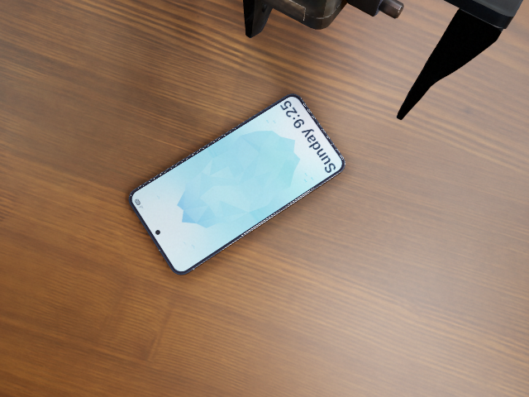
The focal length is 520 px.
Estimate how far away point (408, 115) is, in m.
0.399
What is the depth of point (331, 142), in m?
0.384
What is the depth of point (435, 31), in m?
0.416
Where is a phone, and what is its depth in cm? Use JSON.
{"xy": [244, 193], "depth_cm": 37.3}
